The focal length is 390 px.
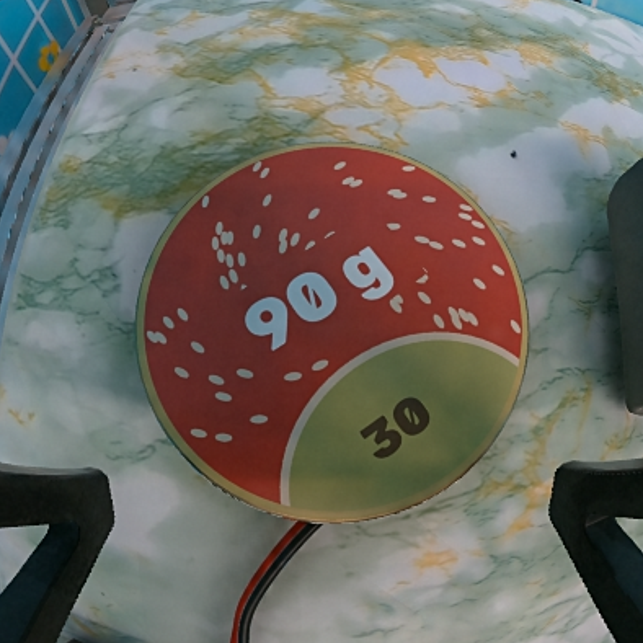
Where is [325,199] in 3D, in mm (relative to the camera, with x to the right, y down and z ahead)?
(1, -31, 93)

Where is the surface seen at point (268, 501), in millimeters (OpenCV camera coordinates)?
(-11, 39, 76)

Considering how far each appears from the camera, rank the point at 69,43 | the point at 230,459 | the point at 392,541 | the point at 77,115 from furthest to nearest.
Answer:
1. the point at 69,43
2. the point at 77,115
3. the point at 392,541
4. the point at 230,459

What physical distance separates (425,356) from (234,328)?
0.140 ft

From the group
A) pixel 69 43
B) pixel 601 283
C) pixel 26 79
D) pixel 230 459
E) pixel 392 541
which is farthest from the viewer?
pixel 69 43

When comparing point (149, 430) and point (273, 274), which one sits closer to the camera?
point (273, 274)

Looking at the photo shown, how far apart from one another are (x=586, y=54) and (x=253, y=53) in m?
0.21

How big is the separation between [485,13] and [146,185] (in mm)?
224

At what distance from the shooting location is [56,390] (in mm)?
112

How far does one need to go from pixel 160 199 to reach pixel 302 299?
82mm

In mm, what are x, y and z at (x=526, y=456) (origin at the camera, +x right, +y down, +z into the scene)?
(65, 46, 109)

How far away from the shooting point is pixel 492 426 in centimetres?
8.0

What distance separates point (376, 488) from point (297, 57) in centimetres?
17.8

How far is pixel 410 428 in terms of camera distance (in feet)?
0.26

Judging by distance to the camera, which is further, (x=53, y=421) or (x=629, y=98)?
(x=629, y=98)

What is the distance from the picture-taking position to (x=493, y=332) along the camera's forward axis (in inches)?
3.36

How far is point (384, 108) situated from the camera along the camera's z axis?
14.3cm

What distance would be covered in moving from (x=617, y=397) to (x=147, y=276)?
0.16 metres

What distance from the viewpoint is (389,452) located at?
0.258 feet

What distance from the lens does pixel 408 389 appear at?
82mm

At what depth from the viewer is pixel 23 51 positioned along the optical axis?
16.5 cm

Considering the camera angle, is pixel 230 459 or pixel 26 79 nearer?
pixel 230 459

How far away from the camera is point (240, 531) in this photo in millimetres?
103
